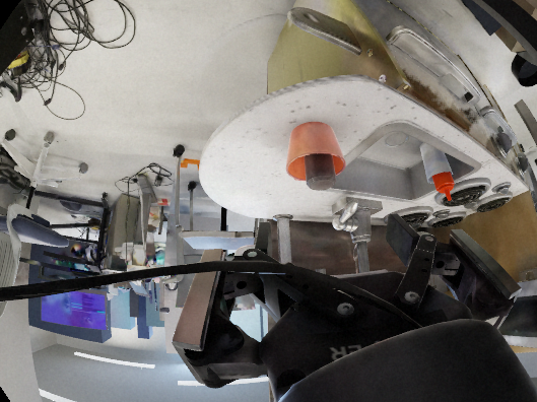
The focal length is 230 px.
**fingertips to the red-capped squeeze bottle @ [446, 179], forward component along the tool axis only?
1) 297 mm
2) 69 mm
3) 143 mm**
3

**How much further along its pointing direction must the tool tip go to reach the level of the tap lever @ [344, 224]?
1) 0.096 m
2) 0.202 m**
2

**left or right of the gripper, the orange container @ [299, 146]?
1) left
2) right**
1

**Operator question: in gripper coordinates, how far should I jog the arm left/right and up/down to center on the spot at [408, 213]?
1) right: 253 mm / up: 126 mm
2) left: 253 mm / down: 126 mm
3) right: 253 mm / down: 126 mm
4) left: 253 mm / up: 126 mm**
3

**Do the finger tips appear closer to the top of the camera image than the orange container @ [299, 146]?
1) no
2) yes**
1

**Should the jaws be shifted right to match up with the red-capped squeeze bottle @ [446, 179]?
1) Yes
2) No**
1

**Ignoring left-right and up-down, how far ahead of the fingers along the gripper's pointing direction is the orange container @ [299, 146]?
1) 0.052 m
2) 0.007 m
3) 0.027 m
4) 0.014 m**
1

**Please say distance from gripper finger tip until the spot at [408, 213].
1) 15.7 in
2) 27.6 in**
1

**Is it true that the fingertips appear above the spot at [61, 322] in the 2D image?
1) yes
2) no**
1

